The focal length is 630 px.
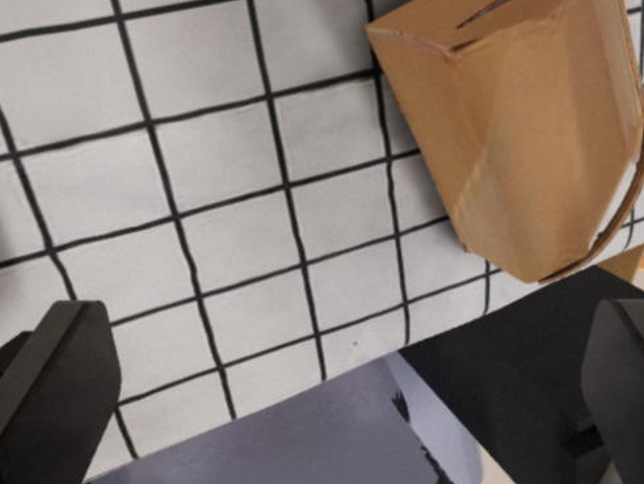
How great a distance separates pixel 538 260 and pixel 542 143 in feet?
0.187

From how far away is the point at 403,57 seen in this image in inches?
9.51

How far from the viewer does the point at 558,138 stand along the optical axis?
22.3 centimetres

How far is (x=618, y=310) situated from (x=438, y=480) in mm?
370

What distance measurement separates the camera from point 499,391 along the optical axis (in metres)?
0.500

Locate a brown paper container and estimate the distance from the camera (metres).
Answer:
(534,201), 0.240 metres

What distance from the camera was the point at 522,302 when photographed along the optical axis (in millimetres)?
529

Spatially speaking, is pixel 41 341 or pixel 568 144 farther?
pixel 568 144

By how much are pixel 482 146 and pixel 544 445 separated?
31.4 cm

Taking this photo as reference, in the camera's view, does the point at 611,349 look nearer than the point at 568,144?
Yes

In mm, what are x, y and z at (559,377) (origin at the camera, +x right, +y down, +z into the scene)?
(170, 96, 440)

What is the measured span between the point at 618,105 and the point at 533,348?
26.9 centimetres

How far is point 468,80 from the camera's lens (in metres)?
0.208

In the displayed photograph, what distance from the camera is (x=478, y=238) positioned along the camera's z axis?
0.288m

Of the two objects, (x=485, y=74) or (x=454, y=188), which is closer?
(x=485, y=74)

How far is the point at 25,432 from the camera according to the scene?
8.3 cm

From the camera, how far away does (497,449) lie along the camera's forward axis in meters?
0.546

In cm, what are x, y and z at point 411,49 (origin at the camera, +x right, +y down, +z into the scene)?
(3.3, -7.1, 23.1)
